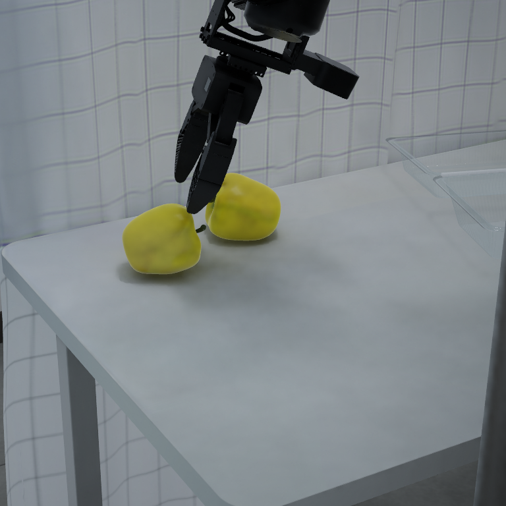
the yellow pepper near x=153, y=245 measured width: 99 mm
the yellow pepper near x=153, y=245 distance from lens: 1191 mm
